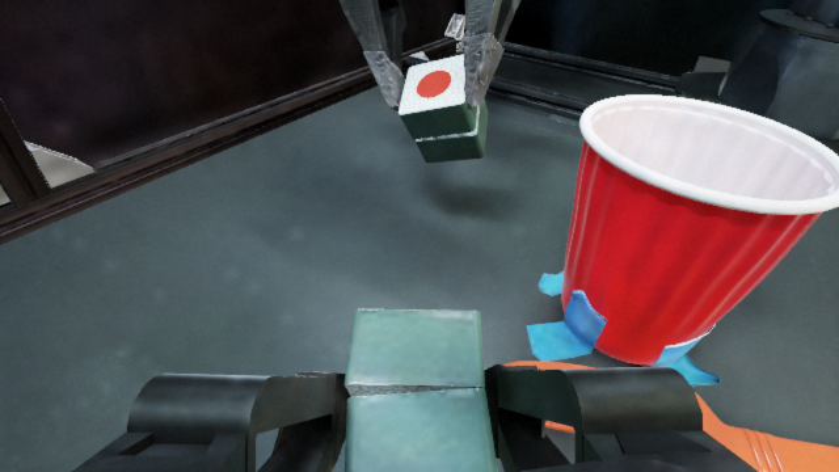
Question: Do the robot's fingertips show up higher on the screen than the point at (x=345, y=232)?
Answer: no

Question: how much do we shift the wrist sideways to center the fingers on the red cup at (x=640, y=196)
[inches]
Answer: 3 right

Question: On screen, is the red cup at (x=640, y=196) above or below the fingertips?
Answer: above

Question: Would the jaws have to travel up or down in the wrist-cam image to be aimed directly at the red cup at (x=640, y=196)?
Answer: up

